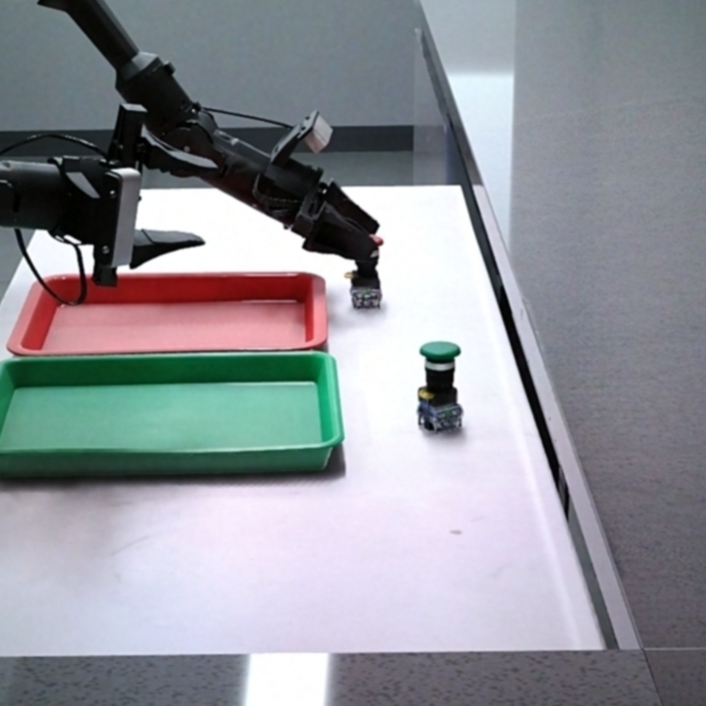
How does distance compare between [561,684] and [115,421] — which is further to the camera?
[115,421]

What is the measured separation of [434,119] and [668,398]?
1821 mm

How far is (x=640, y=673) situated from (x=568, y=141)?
1340 millimetres

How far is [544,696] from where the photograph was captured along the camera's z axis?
108.3 centimetres

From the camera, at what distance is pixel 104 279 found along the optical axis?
1612mm

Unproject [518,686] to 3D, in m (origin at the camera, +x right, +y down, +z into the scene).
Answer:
(0.097, 0.194, 1.093)

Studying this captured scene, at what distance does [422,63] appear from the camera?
363.1 centimetres

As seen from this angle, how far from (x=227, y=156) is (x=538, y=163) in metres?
0.448

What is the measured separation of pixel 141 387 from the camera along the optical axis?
71.53 inches

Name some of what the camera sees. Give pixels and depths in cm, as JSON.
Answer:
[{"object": "green button", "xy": [436, 392], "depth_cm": 170.3}, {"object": "red tray", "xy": [272, 297], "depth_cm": 206.2}, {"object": "green tray", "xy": [247, 414], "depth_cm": 174.9}]

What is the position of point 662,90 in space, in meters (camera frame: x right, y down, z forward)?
(0.437, -0.370, 2.652)

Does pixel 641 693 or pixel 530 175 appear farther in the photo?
pixel 530 175

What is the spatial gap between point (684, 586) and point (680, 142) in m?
1.235

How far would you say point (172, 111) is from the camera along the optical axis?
1.970 meters

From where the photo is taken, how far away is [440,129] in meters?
3.138

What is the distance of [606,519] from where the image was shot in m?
1.309

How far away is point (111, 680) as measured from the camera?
3.609 ft

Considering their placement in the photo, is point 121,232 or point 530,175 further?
point 530,175
